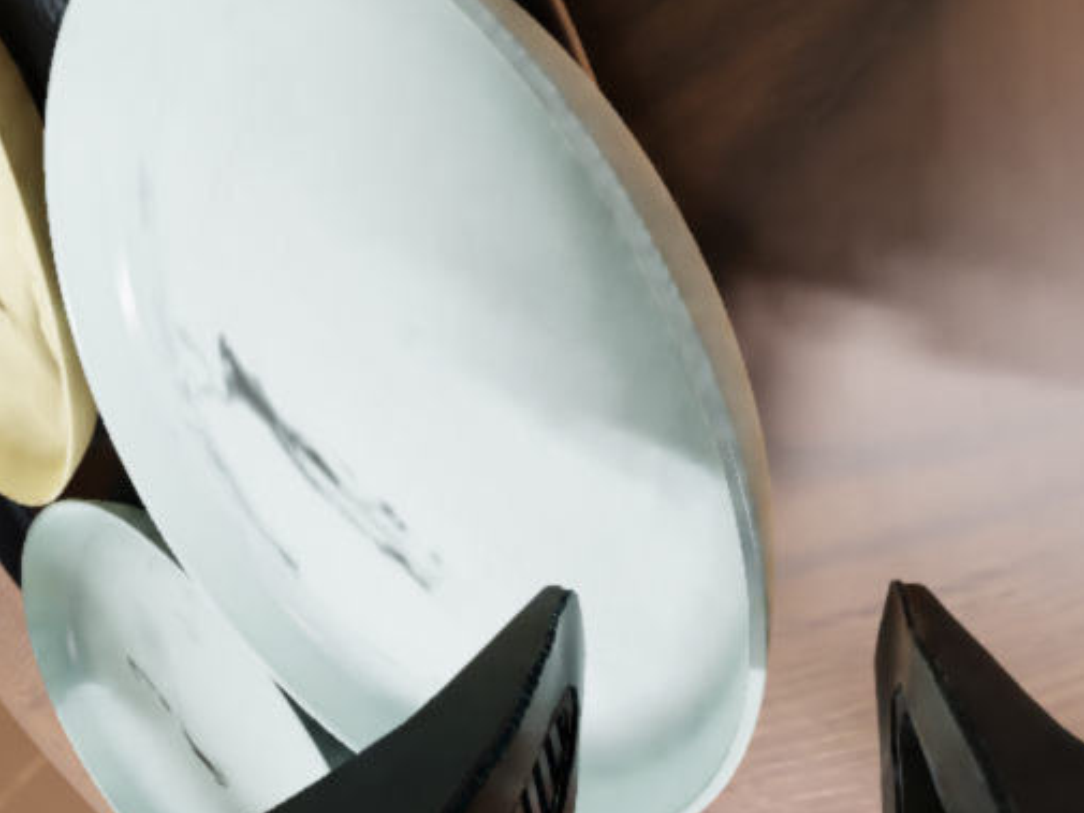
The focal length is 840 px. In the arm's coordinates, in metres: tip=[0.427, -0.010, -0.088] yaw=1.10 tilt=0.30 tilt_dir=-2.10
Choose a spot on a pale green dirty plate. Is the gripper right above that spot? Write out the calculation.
Pale green dirty plate: at (305, 187)
Spot straight below the gripper: (756, 572)
Error right in the picture ~ -0.082 m
Error up in the picture ~ 0.040 m
Picture right, in the arm's axes = (cos(yaw), sin(yaw)) = (cos(1.10), sin(1.10)) = (0.454, 0.891)
Picture up, in the arm's axes = (-sin(yaw), cos(yaw)) = (-0.891, 0.454)
Move = error right * picture right + error up * picture up = -0.082 * (0.454, 0.891) + 0.040 * (-0.891, 0.454) = (-0.073, -0.055) m
Goal = tip + move = (0.427, -0.010) + (-0.073, -0.055) = (0.354, -0.065) m
Length of the move = sqrt((-0.073)**2 + (-0.055)**2) = 0.091 m
Lined up (within 0.02 m)? 0.091 >= 0.02, so no
